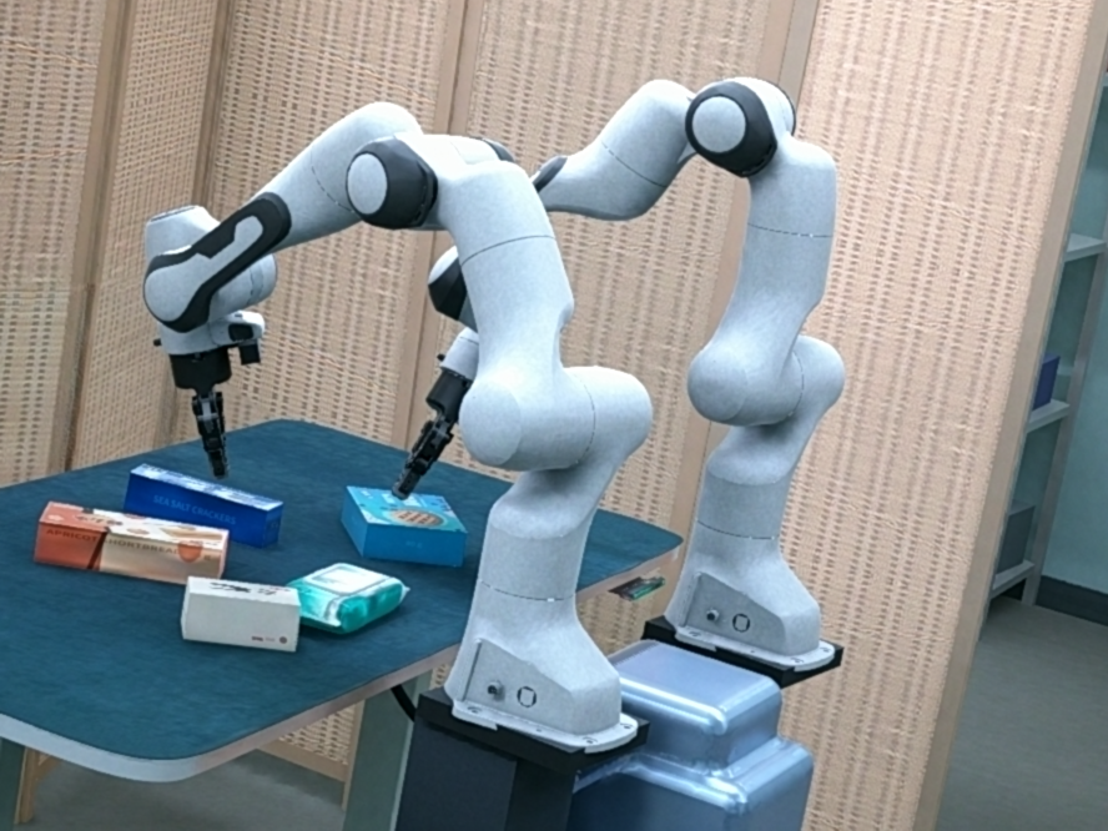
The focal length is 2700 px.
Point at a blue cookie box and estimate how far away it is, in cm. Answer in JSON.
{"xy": [393, 530], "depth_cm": 355.7}
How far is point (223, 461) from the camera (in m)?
3.47
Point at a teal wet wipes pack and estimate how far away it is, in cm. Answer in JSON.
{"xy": [332, 609], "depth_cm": 320.7}
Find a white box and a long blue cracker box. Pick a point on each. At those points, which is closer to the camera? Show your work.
White box: at (232, 610), depth: about 310.5 cm
Long blue cracker box: at (260, 528), depth: about 350.3 cm
Compare the depths: 310.5 < 350.3
Closer: white box
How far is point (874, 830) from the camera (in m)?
4.27
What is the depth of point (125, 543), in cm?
328.5
